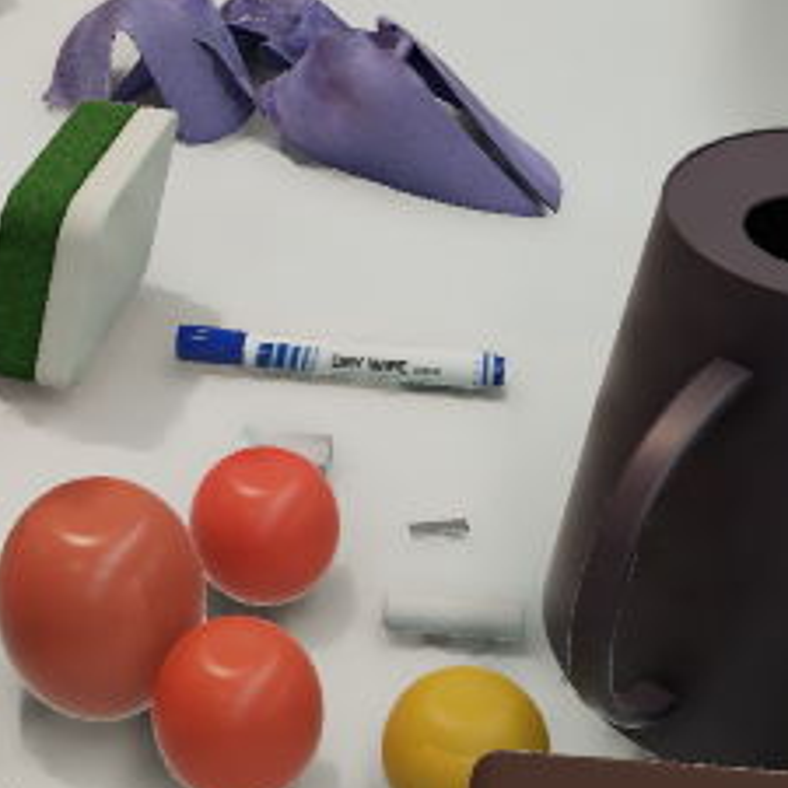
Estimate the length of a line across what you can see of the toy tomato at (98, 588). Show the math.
Real size ≈ 7.5 cm
Edges: (33, 692), (157, 494)
Apparent size = √((157 - 33)² + (692 - 494)²) = 234 px
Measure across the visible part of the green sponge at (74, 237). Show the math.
Real size ≈ 12.1 cm
Edges: (44, 384), (103, 101)
Apparent size = √((103 - 44)² + (384 - 101)²) = 289 px
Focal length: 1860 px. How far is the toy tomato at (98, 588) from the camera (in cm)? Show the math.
Depth = focal length × real size / apparent size = 1860 × 7.5 / 234 = 59.6 cm
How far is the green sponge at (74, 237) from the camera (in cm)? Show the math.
Depth = focal length × real size / apparent size = 1860 × 12.1 / 289 = 77.9 cm
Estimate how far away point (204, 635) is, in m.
0.572
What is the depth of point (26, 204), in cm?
72.5
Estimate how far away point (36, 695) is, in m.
0.603
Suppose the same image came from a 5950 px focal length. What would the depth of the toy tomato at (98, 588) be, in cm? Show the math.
Depth = focal length × real size / apparent size = 5950 × 7.5 / 234 = 190.7 cm
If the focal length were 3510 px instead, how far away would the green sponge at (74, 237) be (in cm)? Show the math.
Depth = focal length × real size / apparent size = 3510 × 12.1 / 289 = 147.0 cm
